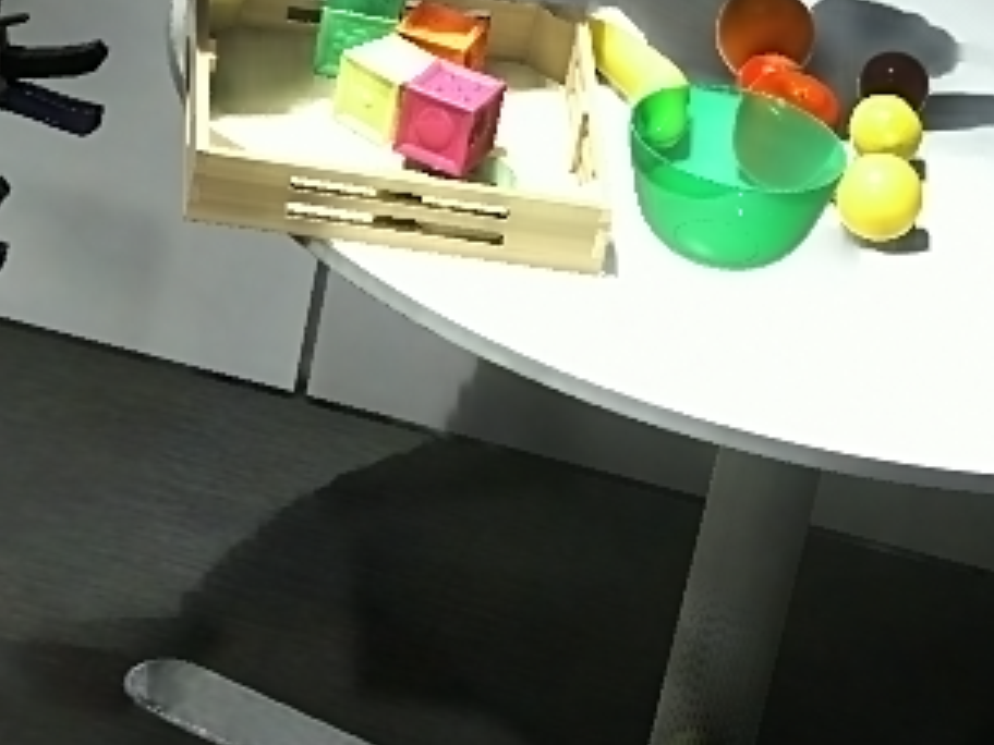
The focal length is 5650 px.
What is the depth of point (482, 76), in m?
3.806
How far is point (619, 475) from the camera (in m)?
4.936
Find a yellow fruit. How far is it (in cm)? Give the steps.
Location: (881, 197)
Edges: (879, 154), (879, 238)
Size in pixels = 238 - 154 = 84 px
Actual size ~ 5.7 cm
Depth = focal length * actual size / size in pixels = 5650 * 5.7 / 84 = 383.4 cm
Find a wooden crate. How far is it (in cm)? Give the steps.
Location: (246, 44)
Edges: (183, 84), (604, 144)
Size in pixels = sqrt((604 - 183)**2 + (144 - 84)**2) = 425 px
Actual size ~ 28.6 cm
Depth = focal length * actual size / size in pixels = 5650 * 28.6 / 425 = 380.2 cm
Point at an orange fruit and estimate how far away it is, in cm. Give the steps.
Location: (789, 17)
Edges: (716, 32), (814, 22)
Size in pixels = sqrt((814 - 716)**2 + (32 - 22)**2) = 99 px
Actual size ~ 7.0 cm
Depth = focal length * actual size / size in pixels = 5650 * 7.0 / 99 = 399.5 cm
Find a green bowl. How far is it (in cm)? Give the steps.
Location: (701, 158)
Edges: (635, 178), (843, 178)
Size in pixels = 843 - 635 = 208 px
Actual size ~ 13.9 cm
Depth = focal length * actual size / size in pixels = 5650 * 13.9 / 208 = 377.6 cm
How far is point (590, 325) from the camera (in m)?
3.690
